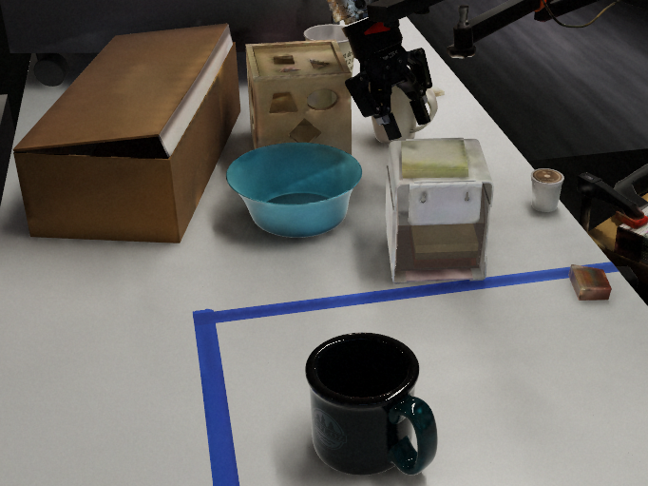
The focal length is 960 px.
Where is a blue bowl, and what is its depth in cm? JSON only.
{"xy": [294, 205], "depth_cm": 120.0}
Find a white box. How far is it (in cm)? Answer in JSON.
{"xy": [441, 209], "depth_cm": 111.4}
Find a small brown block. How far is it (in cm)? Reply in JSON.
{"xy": [600, 290], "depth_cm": 113.8}
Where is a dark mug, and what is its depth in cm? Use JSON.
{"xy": [366, 430], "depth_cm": 85.8}
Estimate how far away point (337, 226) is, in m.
1.285
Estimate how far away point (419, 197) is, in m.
1.103
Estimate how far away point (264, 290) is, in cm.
115.1
